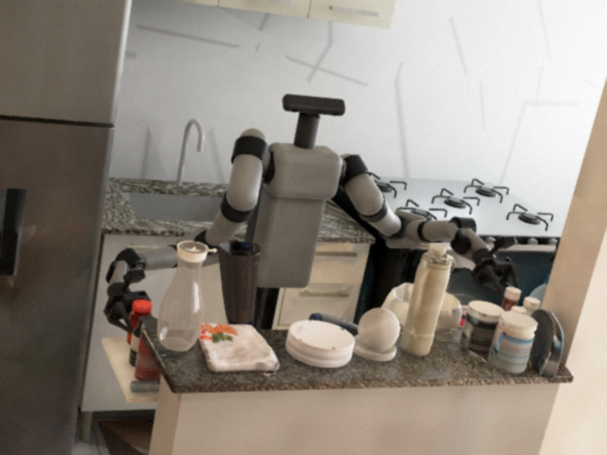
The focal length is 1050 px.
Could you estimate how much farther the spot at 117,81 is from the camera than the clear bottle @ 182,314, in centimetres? 68 centimeters
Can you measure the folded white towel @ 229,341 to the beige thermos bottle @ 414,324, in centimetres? 45 centimeters
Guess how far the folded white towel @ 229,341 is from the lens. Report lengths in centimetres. 239 centimeters
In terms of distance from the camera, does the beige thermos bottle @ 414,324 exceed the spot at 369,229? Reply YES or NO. NO
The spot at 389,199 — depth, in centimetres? 393 centimeters
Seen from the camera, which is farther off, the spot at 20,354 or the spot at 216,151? the spot at 216,151
